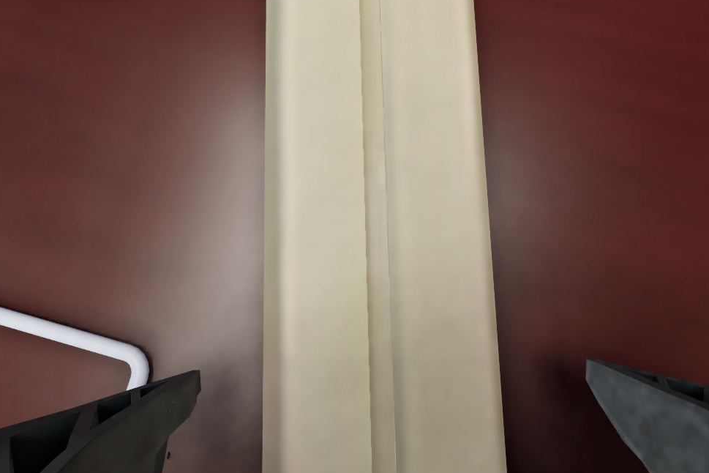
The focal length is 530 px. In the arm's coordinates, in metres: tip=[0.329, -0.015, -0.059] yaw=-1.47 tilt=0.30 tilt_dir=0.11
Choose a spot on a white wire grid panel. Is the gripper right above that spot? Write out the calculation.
White wire grid panel: at (134, 362)
Spot straight below the gripper: (390, 364)
Offset right in the picture ≈ -0.064 m
Offset up in the picture ≈ -0.001 m
Picture right, in the arm's axes = (cos(yaw), sin(yaw)) = (cos(-1.47), sin(-1.47)) = (0.101, -0.995)
Picture up, in the arm's axes = (-sin(yaw), cos(yaw)) = (0.995, 0.101)
Move = offset right × picture right + offset up × picture up = -0.064 × (0.101, -0.995) + (-0.001) × (0.995, 0.101) = (-0.007, 0.064) m
Goal = tip + move = (0.329, -0.015) + (-0.007, 0.064) = (0.322, 0.049) m
Distance to move = √((-0.007)² + 0.064²) = 0.064 m
Lined up (within 0.02 m)? 0.064 ≥ 0.02, so no
